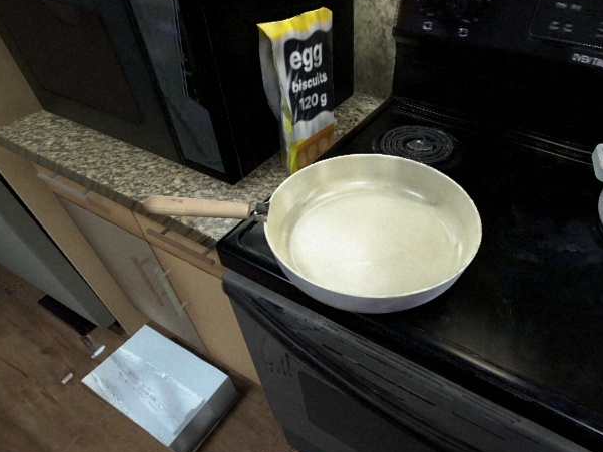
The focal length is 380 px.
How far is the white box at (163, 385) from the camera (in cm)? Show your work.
True span ≈ 42.1 cm
Edges: (116, 349), (216, 425)
Span in pixels = √((216 - 116)² + (425 - 349)²) = 126 px
Distance from the camera = focal length · true span / span in pixels = 380 · 42.1 / 126 = 127.0 cm
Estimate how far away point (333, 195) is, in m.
0.620
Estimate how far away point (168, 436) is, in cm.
109.0
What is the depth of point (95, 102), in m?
0.785
